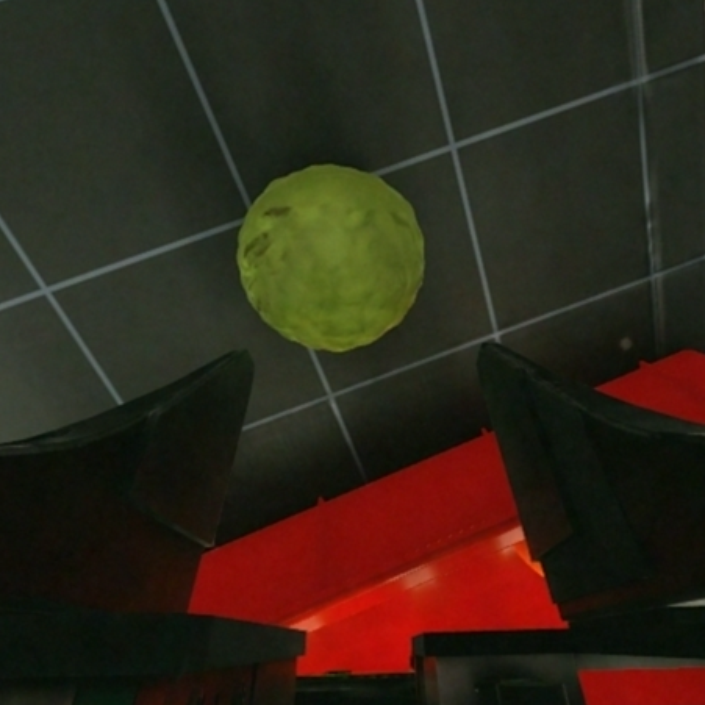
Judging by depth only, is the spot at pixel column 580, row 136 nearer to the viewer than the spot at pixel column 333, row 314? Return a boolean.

False

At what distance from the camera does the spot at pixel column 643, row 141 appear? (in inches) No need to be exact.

7 in from the camera.

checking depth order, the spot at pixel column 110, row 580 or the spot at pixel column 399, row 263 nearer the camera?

The spot at pixel column 110, row 580, it seems.

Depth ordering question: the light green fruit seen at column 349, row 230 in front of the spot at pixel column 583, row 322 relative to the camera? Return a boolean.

True

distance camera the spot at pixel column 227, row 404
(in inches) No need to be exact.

The depth is 5 in.

